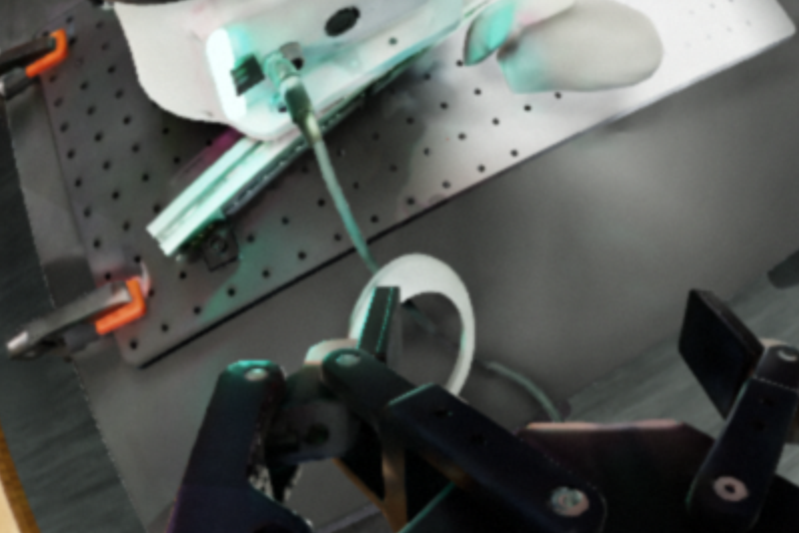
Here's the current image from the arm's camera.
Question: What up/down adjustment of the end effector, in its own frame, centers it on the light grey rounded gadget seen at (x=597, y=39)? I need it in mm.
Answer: 81 mm up

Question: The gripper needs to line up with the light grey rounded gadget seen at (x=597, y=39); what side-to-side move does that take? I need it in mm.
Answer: 59 mm right

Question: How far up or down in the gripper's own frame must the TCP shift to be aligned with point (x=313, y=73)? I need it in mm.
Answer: 59 mm up

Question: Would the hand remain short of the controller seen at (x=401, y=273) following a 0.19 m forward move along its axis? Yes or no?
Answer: No

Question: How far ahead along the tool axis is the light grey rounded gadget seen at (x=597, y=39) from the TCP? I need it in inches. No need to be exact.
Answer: ~7 in

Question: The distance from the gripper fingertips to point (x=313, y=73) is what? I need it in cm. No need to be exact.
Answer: ~23 cm

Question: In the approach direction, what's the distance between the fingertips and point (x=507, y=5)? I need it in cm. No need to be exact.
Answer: ~19 cm

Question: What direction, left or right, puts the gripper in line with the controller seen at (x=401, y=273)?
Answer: Left

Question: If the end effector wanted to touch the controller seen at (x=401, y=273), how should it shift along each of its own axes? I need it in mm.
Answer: 50 mm left; 32 mm down; 94 mm forward

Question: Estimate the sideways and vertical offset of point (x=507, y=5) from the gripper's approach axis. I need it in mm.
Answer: 8 mm right; 99 mm up

